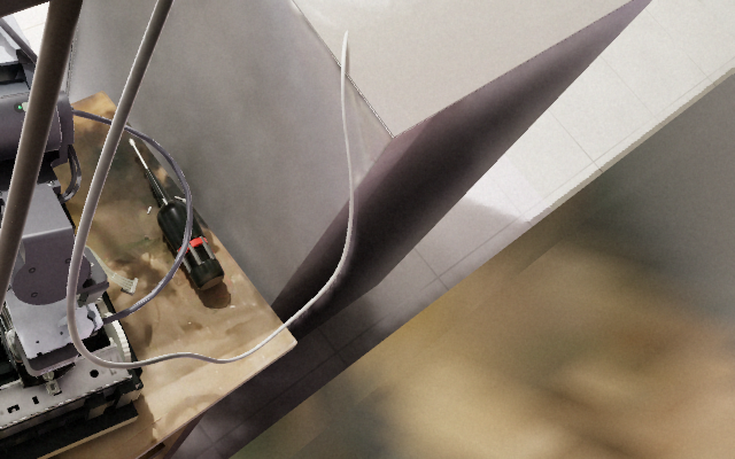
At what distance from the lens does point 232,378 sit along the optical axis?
0.993 m

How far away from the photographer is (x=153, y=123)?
1114 millimetres

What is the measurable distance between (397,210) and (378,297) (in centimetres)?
74.0

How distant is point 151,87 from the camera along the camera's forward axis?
107.4cm

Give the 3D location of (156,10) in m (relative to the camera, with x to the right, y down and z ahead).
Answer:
(-0.054, -0.056, 0.222)

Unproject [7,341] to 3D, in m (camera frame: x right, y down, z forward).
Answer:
(-0.343, 0.107, 0.830)

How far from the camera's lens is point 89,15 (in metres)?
1.116

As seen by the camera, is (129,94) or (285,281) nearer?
(129,94)

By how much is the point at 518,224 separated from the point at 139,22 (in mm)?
1264

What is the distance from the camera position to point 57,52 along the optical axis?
0.206m

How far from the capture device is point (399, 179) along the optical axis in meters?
0.946

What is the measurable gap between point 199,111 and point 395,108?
12.70 inches

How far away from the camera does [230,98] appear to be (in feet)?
3.083

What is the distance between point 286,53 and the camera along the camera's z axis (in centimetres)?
82.3

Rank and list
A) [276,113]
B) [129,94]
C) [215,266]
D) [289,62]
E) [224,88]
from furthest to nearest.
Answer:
1. [215,266]
2. [224,88]
3. [276,113]
4. [289,62]
5. [129,94]

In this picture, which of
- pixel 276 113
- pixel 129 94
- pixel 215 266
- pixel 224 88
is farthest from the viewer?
pixel 215 266

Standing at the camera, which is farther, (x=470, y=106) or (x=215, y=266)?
(x=215, y=266)

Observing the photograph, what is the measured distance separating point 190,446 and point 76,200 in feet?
2.264

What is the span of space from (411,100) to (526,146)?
148.7 cm

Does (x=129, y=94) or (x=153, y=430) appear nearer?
(x=129, y=94)

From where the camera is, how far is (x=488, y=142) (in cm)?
116.8

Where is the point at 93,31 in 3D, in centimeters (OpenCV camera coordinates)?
(-35.4, -25.6, 112.7)

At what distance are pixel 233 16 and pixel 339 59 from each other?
15.5cm
